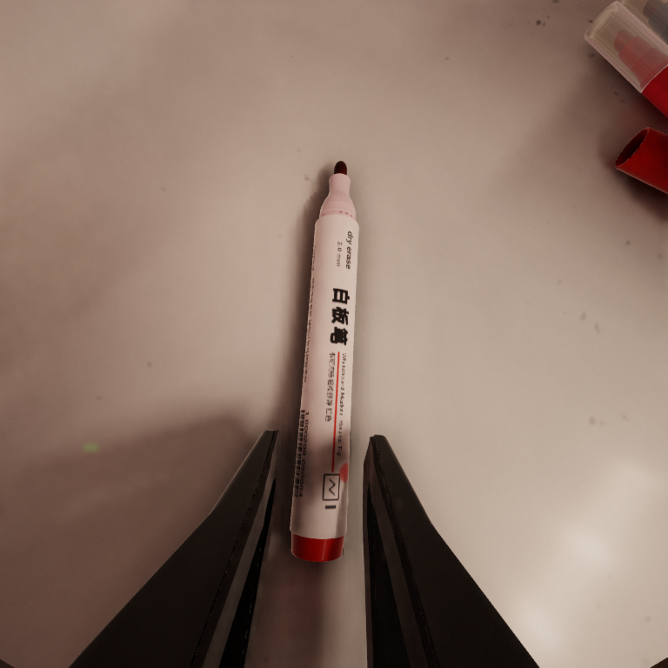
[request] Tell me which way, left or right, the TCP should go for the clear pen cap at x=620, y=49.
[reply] Right
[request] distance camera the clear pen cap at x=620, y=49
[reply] ~6.0 inches
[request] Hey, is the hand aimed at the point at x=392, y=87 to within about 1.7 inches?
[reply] No
